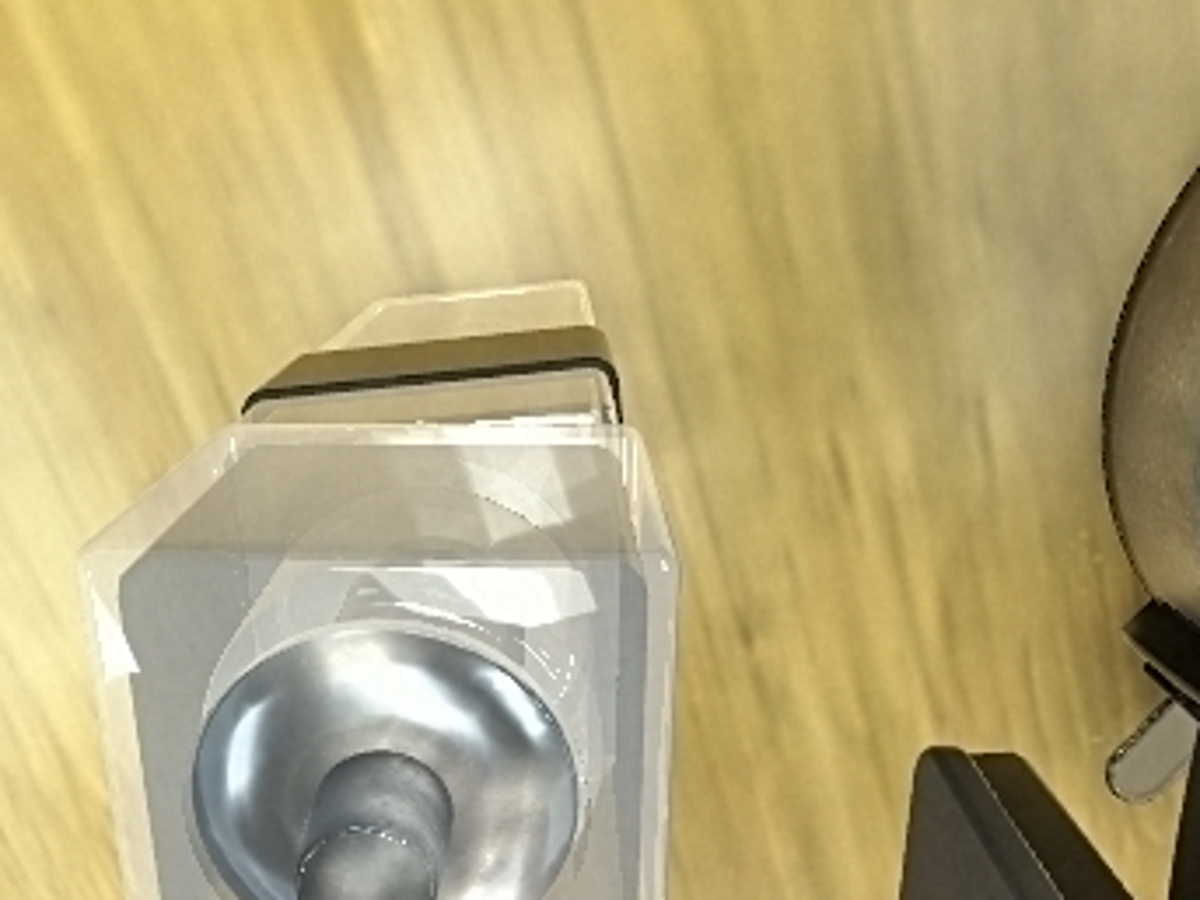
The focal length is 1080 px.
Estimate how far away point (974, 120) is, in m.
0.210
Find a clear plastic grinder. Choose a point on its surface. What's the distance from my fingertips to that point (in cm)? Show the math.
Where the fingertips would meet: at (400, 797), depth ≈ 8.8 cm
Clear plastic grinder: at (477, 572), depth ≈ 7.8 cm
Forward = object depth - fingertip depth = 7.8 - 8.8 = -1.0 cm
Right of the fingertips ≈ 0.7 cm
Down from the fingertips ≈ -1.9 cm
Distance = √(forward² + right² + down²) = √((-1.0)² + 0.7² + (-1.9)²) = 2.3 cm
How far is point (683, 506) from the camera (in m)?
0.236
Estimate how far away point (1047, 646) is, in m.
0.246
